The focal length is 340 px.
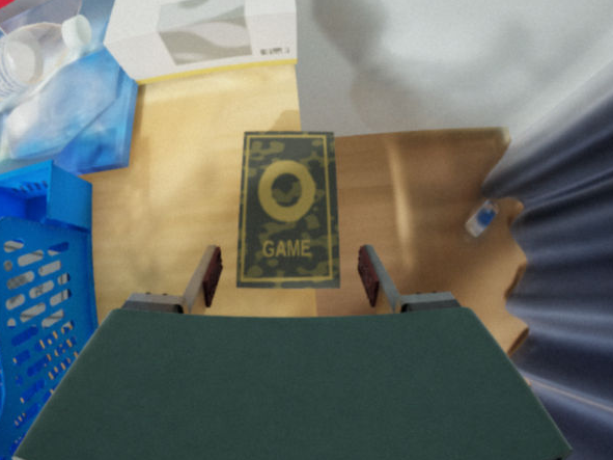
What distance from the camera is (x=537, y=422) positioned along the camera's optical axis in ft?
0.225

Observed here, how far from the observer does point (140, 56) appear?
0.702 ft

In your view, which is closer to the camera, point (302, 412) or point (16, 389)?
point (302, 412)

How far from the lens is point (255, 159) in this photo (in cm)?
20.5

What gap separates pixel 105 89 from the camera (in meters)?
0.228

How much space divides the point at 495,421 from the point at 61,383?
126 millimetres

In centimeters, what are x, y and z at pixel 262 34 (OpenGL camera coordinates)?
(-3.0, 14.2, -21.4)

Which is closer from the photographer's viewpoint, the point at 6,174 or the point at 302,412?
the point at 302,412

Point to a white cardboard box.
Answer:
[177,29]

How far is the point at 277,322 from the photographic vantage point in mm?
116

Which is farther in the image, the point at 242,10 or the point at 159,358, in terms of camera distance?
the point at 242,10

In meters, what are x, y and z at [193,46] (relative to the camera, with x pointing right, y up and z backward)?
(-0.084, 0.137, -0.215)

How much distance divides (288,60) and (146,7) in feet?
0.405

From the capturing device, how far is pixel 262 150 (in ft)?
0.676

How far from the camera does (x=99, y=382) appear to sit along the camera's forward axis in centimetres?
8.0

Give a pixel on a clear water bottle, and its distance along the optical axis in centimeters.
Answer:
(47, 50), 19.9 centimeters

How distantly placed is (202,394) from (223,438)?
0.016m

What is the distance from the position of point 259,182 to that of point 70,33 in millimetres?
218

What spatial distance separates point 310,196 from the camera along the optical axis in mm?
203
